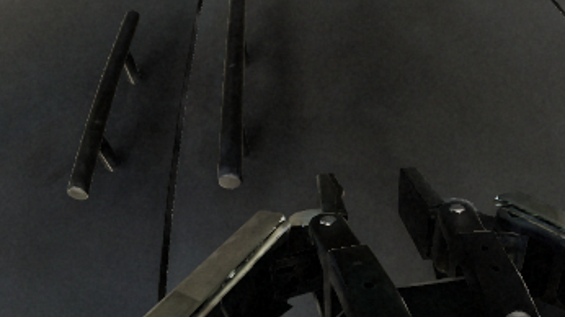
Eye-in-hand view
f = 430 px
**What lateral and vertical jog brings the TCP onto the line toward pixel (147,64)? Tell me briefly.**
The horizontal and vertical correction to target pixel (147,64) is 5.3 inches left and 1.3 inches up.

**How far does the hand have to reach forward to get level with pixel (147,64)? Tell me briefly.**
The approach depth from the fingertips to pixel (147,64) is about 5.8 inches.

